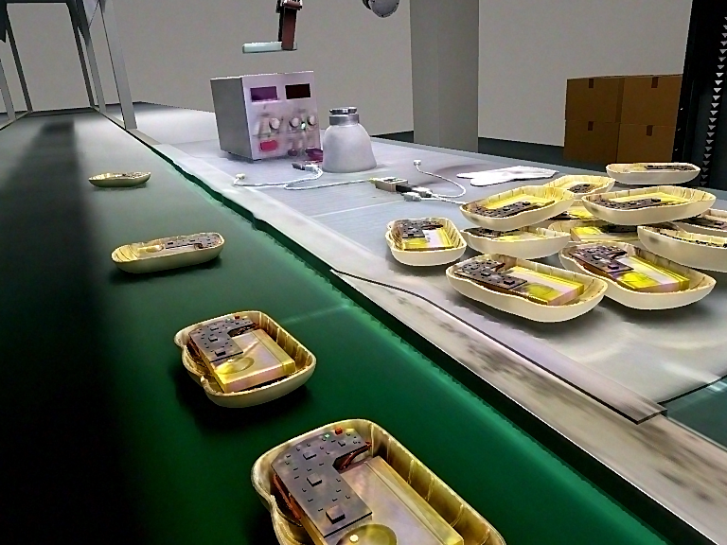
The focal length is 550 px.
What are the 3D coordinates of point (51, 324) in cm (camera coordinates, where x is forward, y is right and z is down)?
(40.3, -22.8, 3.8)

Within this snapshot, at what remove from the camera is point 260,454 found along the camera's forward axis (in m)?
0.248

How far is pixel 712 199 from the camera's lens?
0.431m

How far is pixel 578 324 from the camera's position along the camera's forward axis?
324mm

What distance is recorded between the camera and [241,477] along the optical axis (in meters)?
0.235

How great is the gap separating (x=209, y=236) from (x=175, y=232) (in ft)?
0.365

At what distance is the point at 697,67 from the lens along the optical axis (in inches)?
41.65

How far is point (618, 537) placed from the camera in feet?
0.634

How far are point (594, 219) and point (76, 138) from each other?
76.12 inches

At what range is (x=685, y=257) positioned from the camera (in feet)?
1.138

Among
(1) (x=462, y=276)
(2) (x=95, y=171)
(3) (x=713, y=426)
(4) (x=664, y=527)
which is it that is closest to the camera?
(4) (x=664, y=527)

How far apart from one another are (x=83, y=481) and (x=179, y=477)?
0.138ft

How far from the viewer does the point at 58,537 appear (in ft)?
0.687

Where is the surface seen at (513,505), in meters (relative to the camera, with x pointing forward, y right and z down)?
(0.210, 0.057, 0.089)

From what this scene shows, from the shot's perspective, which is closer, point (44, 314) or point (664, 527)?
point (664, 527)

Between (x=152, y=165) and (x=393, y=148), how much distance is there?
510mm

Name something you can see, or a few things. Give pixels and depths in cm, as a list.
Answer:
- cream rounded tray [634,209]: 41.8 cm
- cream open casing [246,360]: 29.7 cm
- pale green slab [262,47]: 97.1 cm

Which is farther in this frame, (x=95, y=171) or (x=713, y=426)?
(x=95, y=171)
